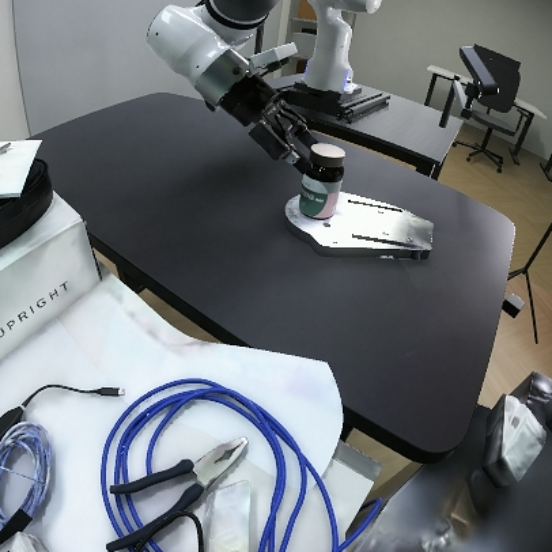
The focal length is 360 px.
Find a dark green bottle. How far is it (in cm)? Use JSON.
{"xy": [320, 205], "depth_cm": 56.1}
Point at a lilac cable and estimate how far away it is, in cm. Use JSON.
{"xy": [37, 498], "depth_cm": 26.1}
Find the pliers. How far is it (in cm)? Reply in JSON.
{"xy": [208, 464], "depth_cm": 33.3}
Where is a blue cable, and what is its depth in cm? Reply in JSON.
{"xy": [272, 426], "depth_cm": 37.5}
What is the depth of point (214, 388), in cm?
38.5
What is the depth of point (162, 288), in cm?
47.1
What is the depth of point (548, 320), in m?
1.69
